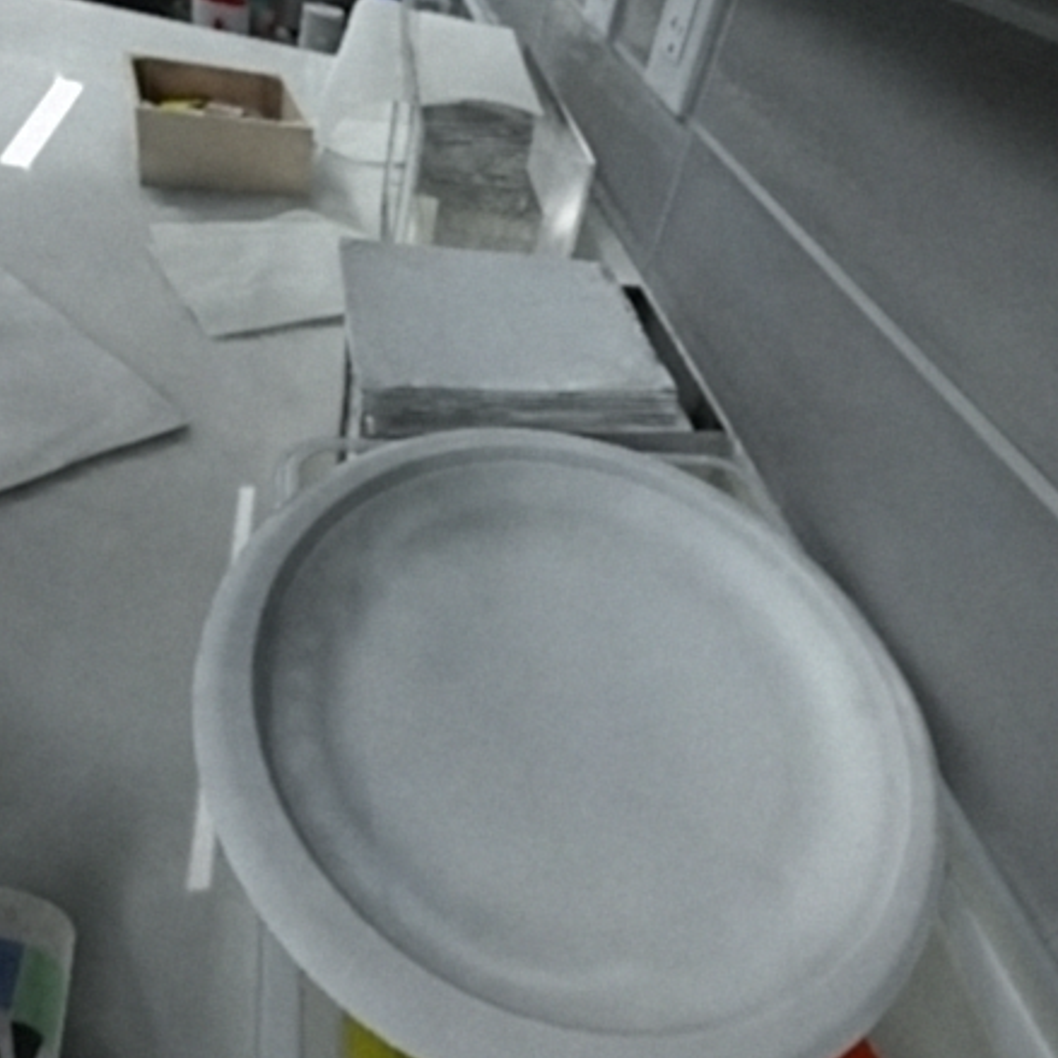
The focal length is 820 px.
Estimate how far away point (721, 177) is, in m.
0.434
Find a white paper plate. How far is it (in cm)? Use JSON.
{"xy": [601, 912], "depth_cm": 21.2}
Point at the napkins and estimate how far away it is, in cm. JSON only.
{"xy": [589, 355], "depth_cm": 38.4}
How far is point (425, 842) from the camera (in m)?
0.211
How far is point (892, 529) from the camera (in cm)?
30.0
